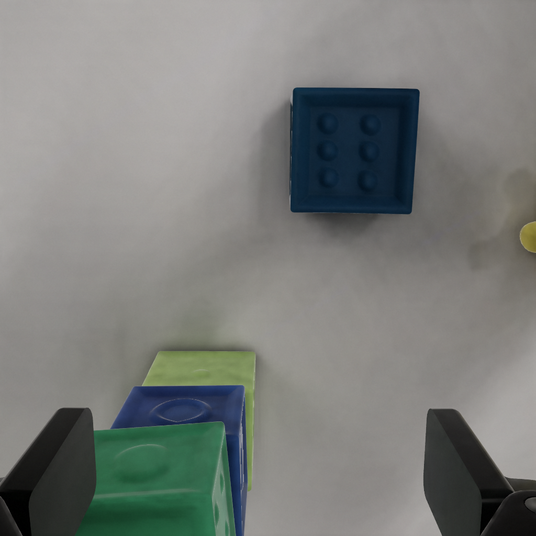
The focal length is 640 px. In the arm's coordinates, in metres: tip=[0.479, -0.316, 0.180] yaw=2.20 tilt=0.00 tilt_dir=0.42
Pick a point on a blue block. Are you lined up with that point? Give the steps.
Blue block: pixel (353, 166)
Spot straight below the gripper: (264, 262)
Offset right in the image ≈ 0.039 m
Offset up in the image ≈ 0.054 m
Image right, in the arm's axes = (cos(yaw), sin(yaw)) = (cos(2.20), sin(2.20)) = (-0.589, 0.808)
Image up, in the arm's axes = (-sin(yaw), cos(yaw)) = (-0.808, -0.589)
Move = offset right * image right + offset up * image up = 0.039 * (-0.589, 0.808) + 0.054 * (-0.808, -0.589) = (-0.067, 0.000) m
New position = tip + move = (0.479, -0.316) + (-0.067, 0.000) = (0.412, -0.316) m
Distance to move = sqrt((-0.067)^2 + 0.000^2) = 0.067 m
Lined up (within 0.02 m)? 0.067 >= 0.02, so no
